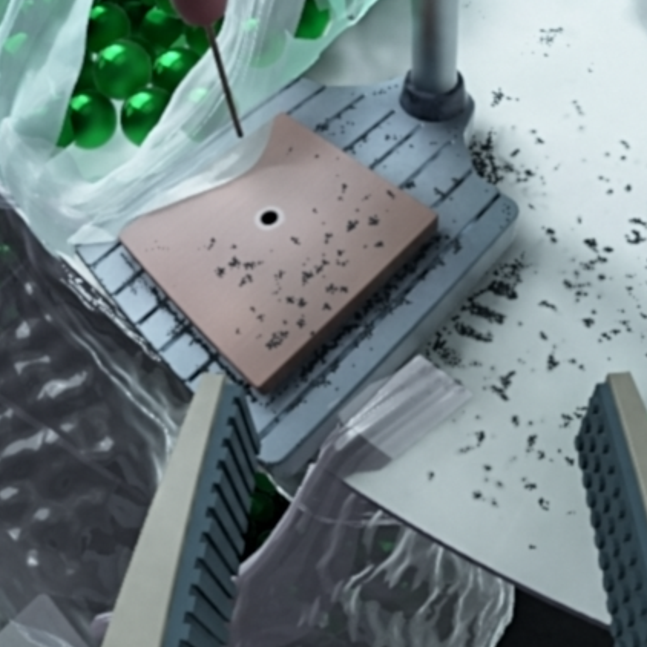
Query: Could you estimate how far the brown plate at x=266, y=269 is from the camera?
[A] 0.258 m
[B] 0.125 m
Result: [A]
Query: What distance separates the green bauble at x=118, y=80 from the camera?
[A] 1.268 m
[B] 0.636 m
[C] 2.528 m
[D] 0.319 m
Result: [D]
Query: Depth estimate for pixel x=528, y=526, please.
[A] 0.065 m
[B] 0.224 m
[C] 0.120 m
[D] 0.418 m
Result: [B]
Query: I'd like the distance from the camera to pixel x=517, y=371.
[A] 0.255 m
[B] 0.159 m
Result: [A]
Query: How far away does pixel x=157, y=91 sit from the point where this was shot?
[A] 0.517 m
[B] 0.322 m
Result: [B]
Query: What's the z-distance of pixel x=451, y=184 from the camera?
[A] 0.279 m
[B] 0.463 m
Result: [A]
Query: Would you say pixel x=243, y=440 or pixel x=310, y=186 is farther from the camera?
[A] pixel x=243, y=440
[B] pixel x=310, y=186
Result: [B]
